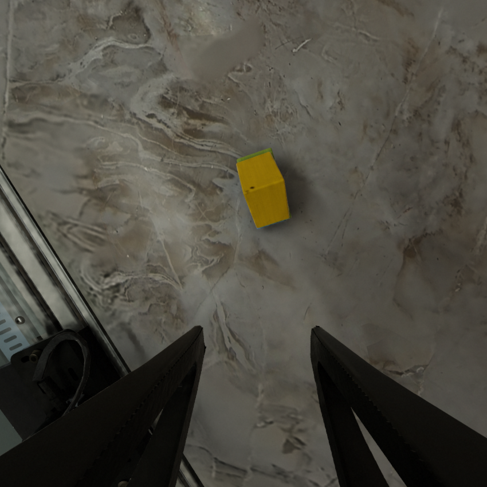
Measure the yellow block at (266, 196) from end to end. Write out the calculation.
Physical span ≈ 5.3 cm
Endpoints: (253, 157), (276, 222)
Apparent span = √((276 - 253)² + (222 - 157)²) = 69 px
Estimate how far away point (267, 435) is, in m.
0.22
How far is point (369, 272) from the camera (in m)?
0.19
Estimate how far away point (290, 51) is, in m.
0.16
